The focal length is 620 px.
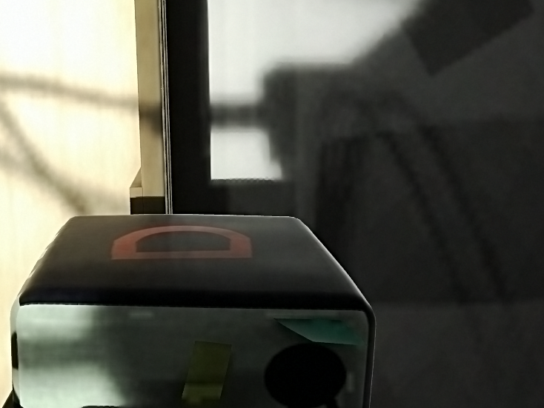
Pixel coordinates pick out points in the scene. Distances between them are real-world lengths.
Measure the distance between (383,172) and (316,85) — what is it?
53 mm

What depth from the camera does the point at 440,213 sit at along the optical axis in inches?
12.22

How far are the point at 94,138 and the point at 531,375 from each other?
246 mm

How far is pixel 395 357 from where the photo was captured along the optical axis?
1.068 feet

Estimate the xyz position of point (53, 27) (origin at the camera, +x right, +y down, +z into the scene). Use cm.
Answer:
(-9.8, -7.9, 26.4)

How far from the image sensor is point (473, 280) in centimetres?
32.0

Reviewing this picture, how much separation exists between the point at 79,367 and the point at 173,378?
20 millimetres

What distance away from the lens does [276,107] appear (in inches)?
11.39

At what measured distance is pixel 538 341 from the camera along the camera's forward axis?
0.332 m

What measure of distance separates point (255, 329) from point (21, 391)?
53 millimetres

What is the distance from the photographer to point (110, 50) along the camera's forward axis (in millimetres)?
269

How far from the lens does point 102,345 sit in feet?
0.432

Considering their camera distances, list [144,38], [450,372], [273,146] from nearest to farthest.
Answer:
[144,38]
[273,146]
[450,372]

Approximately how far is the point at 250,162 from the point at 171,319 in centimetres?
16.8

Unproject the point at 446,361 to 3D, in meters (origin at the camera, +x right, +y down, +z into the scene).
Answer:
(0.086, 0.078, 0.329)

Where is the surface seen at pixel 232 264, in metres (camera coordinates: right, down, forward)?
(-0.010, 0.015, 0.152)

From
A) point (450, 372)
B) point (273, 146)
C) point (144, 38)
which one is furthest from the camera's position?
point (450, 372)

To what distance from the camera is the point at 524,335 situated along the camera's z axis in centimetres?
33.0

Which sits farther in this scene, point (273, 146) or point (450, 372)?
point (450, 372)

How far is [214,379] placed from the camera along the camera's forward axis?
134 millimetres

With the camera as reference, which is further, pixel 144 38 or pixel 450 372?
pixel 450 372

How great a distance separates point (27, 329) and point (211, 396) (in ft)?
0.137
